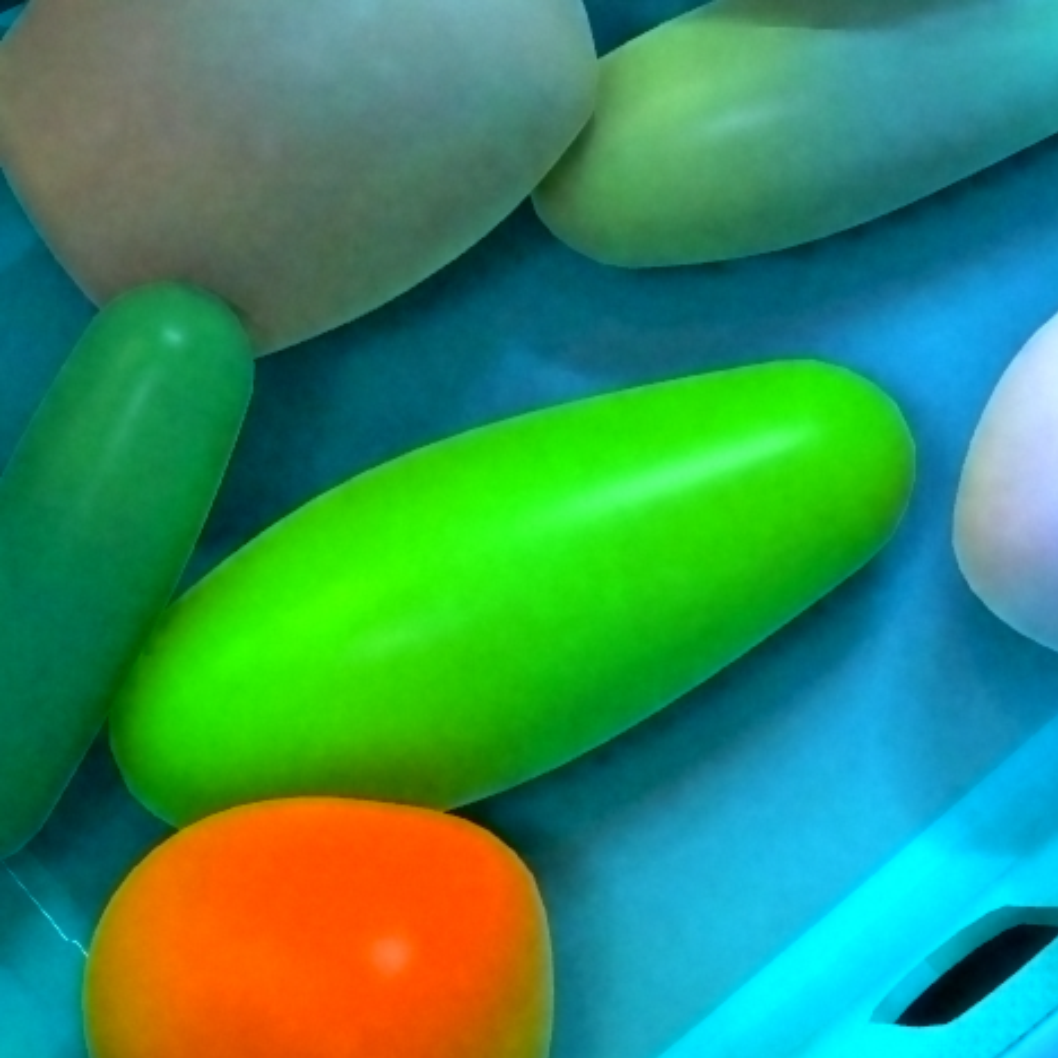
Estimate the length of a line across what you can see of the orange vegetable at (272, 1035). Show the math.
Physical size ≈ 3.9 cm
Opposite edges: (85, 1035), (551, 1035)
Size in pixels = 551 − 85 = 466 px
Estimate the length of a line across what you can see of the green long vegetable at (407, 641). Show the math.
Physical size ≈ 7.4 cm
Opposite edges: (119, 768), (906, 424)
Size in pixels = √((906 − 119)² + (768 − 424)²) = 859 px
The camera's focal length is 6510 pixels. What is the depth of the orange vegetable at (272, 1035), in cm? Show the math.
Depth = focal length × physical size / size in pixels = 6510 × 3.9 / 466 = 54.5 cm
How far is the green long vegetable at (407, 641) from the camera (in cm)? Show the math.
Depth = focal length × physical size / size in pixels = 6510 × 7.4 / 859 = 56.1 cm
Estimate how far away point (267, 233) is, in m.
0.55
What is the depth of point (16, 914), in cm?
57.4
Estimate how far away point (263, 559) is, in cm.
55.7
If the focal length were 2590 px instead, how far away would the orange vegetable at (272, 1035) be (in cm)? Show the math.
Depth = focal length × physical size / size in pixels = 2590 × 3.9 / 466 = 21.7 cm
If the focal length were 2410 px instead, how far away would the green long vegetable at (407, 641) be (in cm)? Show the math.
Depth = focal length × physical size / size in pixels = 2410 × 7.4 / 859 = 20.8 cm
